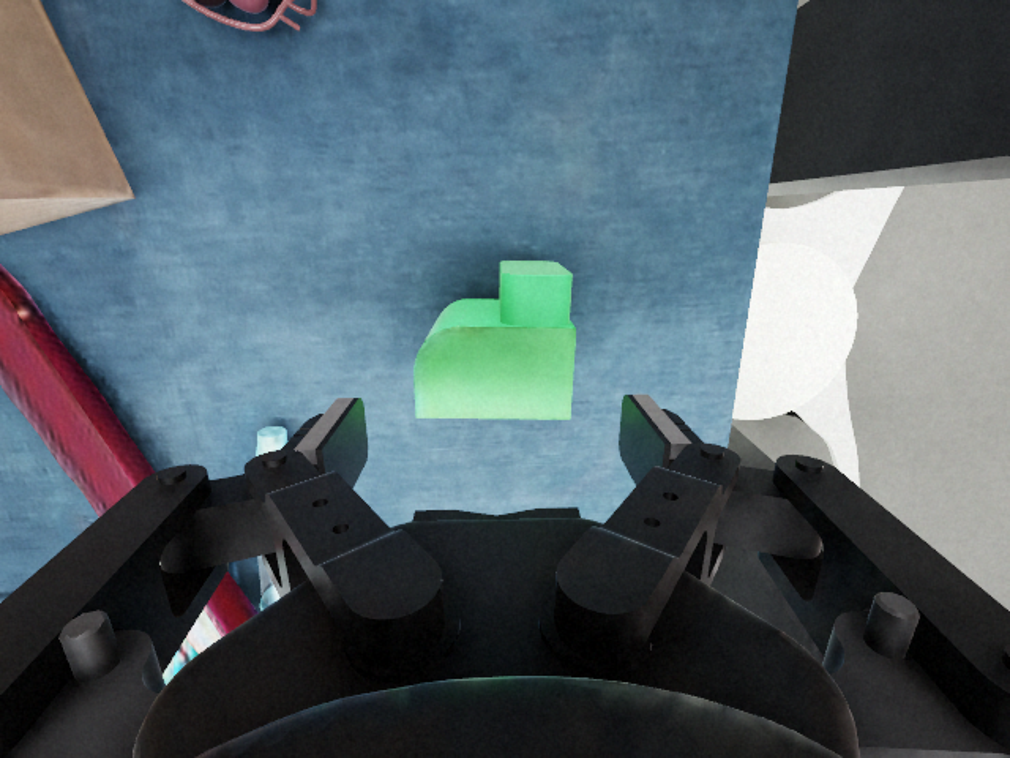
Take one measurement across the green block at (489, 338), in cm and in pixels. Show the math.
Real span ≈ 5.6 cm
Endpoints: (426, 338), (575, 340)
Span in the image = √((575 − 426)² + (340 − 338)²) = 149 px
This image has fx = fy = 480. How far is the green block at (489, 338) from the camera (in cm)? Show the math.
Distance from the camera = focal length × real span / span in the image = 480 × 5.6 / 149 = 18.0 cm
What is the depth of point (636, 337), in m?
0.243
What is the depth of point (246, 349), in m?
0.242
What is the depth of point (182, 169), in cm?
21.5
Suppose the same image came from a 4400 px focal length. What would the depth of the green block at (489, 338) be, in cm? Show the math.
Distance from the camera = focal length × real span / span in the image = 4400 × 5.6 / 149 = 165.4 cm
